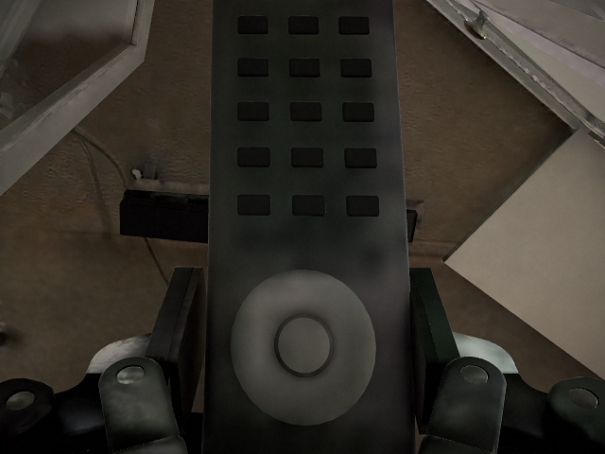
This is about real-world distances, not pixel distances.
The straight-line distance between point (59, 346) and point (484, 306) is 1.08 meters.
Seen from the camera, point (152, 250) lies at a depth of 1.48 meters.
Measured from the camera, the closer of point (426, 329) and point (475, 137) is point (426, 329).
